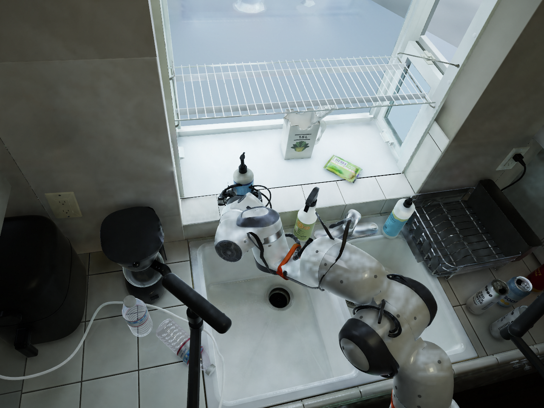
* **the silver can located at [481, 304] ↔ the black coffee maker located at [133, 239] distance:** 42 inches
* **depth of the dish rack cutlery holder located at [513, 226]:** 51 inches
* **closer one (the point at [229, 126], the silver can located at [481, 304]):** the silver can located at [481, 304]
* **the black coffee maker located at [133, 239] distance from viewpoint:** 40 inches
